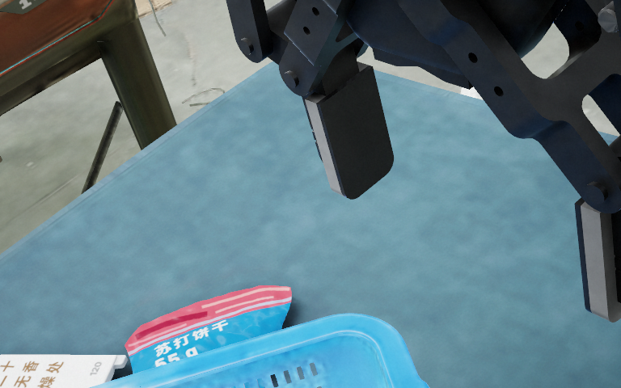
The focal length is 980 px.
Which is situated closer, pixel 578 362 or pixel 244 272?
pixel 578 362

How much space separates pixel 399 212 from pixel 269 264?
0.109 meters

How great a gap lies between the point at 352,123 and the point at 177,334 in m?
0.433

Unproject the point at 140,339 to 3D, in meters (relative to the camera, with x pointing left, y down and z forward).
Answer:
(0.122, 0.104, 0.700)

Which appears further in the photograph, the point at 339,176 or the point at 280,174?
the point at 280,174

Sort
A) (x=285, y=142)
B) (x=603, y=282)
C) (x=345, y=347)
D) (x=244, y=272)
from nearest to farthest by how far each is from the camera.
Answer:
(x=603, y=282) < (x=345, y=347) < (x=244, y=272) < (x=285, y=142)

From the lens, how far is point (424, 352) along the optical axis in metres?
0.648

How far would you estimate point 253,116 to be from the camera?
3.055 ft

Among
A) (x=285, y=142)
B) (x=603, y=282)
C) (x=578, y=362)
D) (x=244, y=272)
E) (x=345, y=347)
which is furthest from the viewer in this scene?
(x=285, y=142)

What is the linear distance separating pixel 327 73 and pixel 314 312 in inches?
17.37

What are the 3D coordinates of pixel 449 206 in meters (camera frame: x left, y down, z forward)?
(-0.108, 0.010, 0.760)

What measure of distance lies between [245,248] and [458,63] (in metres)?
0.577

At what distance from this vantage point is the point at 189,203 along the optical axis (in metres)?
0.844

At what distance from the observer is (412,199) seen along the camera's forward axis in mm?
778

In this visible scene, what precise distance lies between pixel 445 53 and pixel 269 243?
56.1cm

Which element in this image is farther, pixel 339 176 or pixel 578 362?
pixel 578 362

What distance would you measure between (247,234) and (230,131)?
16.0 cm

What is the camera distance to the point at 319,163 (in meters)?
0.846

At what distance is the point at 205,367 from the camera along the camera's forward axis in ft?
1.757

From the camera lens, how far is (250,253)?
0.772 meters

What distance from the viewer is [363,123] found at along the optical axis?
293 millimetres

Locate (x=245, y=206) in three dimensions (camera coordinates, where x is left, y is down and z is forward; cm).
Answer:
(5.5, 1.1, 82.2)

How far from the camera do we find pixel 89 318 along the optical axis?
0.756 metres
